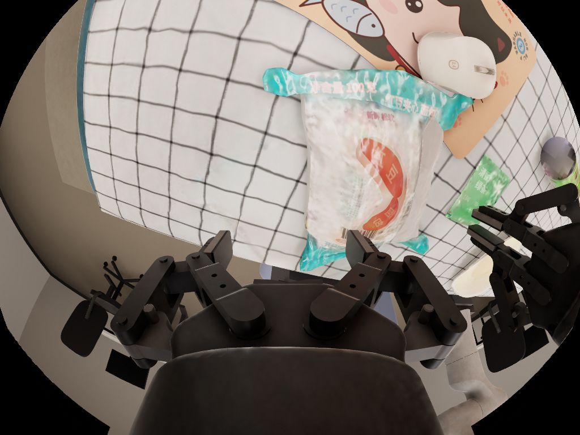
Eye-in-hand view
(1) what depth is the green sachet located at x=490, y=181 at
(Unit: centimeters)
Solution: 18.1 cm
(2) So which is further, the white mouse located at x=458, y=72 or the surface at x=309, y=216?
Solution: the surface at x=309, y=216
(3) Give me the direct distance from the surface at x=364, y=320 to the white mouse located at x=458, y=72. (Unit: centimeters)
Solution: 18.4 cm
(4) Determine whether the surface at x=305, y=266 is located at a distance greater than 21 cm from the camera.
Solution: yep
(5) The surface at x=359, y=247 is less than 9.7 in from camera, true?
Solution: yep
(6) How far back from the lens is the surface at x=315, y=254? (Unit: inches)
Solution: 10.0 in
